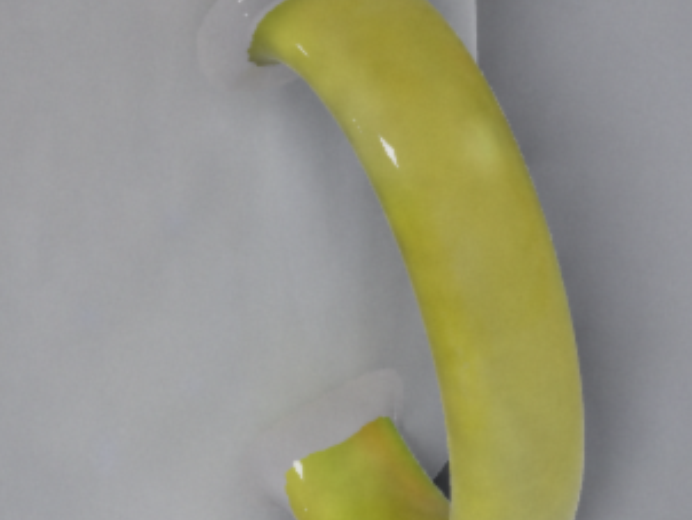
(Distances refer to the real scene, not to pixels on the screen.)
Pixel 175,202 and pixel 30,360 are 26 mm apart.
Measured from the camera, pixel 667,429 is 422 mm away.
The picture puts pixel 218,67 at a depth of 354 mm.
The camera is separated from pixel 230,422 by 387 mm.
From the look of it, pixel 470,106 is 341 mm from the camera.
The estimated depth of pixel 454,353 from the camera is 344 mm.
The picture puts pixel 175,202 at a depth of 365 mm.
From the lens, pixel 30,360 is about 378 mm away.
